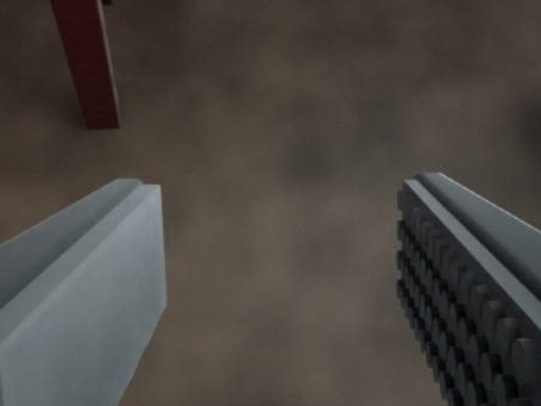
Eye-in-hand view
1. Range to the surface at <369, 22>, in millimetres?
It's 1201 millimetres away.
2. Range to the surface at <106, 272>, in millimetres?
It's 77 millimetres away.
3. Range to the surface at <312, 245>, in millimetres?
It's 1055 millimetres away.
